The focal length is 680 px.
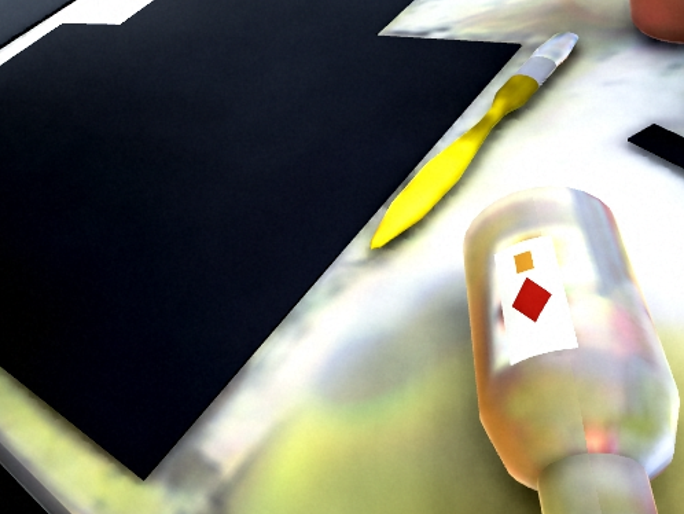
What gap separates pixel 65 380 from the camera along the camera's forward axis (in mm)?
356

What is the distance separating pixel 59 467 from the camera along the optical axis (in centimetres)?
31.7

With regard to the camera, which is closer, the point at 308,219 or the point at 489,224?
the point at 489,224

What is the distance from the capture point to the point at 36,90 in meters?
0.680

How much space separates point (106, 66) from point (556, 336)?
0.585 meters

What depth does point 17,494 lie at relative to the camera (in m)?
1.139

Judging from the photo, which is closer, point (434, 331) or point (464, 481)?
point (464, 481)

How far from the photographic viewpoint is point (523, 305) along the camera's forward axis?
0.751 feet

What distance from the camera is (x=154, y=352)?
35.1 centimetres

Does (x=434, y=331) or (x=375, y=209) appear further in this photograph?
(x=375, y=209)

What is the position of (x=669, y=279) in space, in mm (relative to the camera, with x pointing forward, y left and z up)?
(297, -138, -9)

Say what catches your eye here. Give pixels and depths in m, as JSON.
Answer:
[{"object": "black flat sheet", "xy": [50, 202], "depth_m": 0.500}, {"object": "yellow brush", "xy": [431, 182], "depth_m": 0.371}, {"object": "glue bottle", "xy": [574, 287], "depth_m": 0.228}]

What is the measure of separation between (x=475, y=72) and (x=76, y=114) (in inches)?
14.25

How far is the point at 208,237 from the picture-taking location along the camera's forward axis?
41.0 centimetres

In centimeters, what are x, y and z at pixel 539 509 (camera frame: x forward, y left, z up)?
(24.3, -6.8, -8.8)

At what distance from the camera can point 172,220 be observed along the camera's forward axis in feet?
1.426

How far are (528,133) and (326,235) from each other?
0.131m

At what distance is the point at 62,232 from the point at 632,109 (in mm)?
370
